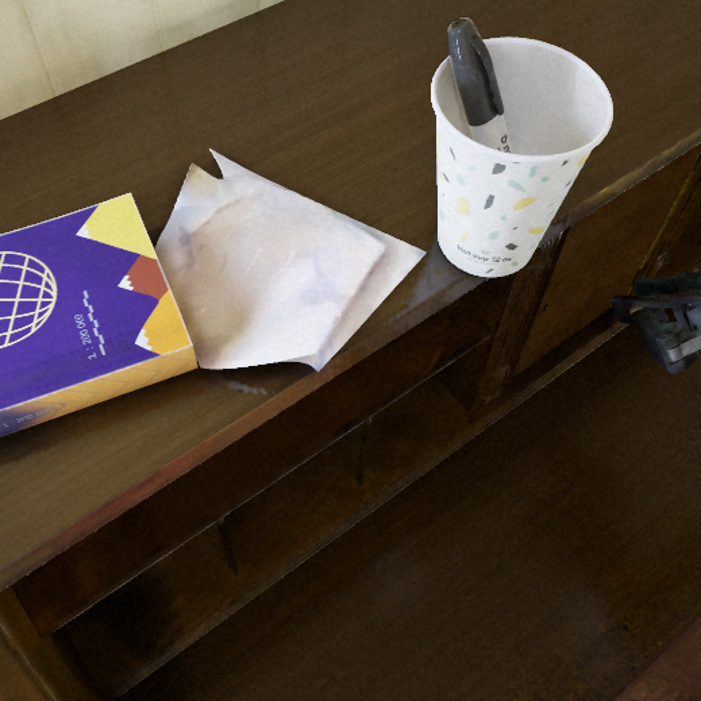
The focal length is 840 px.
| Distance (pixel [590, 101], pixel [261, 162]) (mm) | 208 |
| Distance (the purple book at [64, 335], the crumpled white paper at [287, 249]) (mm) | 133 |
| Distance (pixel [345, 69], pixel [355, 642]) (mm) | 414 |
| Distance (pixel [407, 335], pixel [64, 578]) (mm) | 276 |
| depth reading for pixel [590, 101] (mm) | 426 |
| depth at pixel [355, 642] (mm) | 628 |
